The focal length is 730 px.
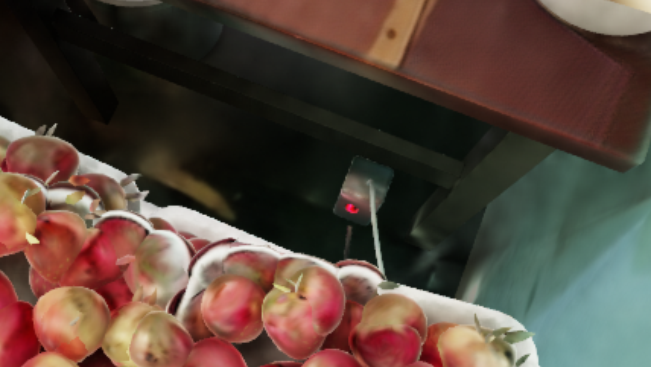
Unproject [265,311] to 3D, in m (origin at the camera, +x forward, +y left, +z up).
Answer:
(0.292, 0.024, -0.051)

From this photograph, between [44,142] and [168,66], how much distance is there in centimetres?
63.6

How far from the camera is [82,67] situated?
113.0 cm

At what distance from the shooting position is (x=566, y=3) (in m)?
0.623

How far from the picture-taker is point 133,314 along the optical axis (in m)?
0.293

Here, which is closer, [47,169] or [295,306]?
[295,306]

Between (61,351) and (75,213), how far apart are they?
5.8 cm

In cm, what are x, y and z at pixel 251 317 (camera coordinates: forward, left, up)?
(29.4, 3.0, -5.4)

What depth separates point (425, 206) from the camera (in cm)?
120.7

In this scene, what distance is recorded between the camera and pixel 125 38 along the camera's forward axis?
96.7cm

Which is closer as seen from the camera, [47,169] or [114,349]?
[114,349]

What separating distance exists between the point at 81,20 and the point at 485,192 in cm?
57.5

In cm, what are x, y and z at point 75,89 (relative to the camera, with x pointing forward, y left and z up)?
(119.2, 41.2, 15.6)

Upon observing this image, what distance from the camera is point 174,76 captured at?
0.992 metres

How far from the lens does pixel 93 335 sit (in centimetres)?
28.6

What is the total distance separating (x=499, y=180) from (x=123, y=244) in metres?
0.644

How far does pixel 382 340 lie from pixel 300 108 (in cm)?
69.4

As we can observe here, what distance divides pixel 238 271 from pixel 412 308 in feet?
0.239

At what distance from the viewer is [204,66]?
96.5 centimetres

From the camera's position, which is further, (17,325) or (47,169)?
(47,169)

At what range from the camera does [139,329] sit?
28.6 cm
